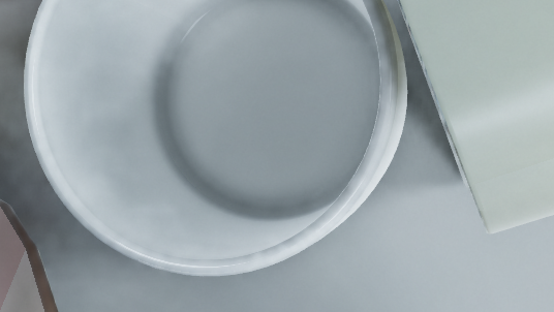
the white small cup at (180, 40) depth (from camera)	19 cm.
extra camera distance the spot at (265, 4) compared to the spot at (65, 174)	5 cm.
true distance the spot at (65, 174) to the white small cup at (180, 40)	6 cm.
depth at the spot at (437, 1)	7 cm.
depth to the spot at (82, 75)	15 cm.
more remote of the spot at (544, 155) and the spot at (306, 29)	The spot at (306, 29).
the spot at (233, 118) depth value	18 cm.
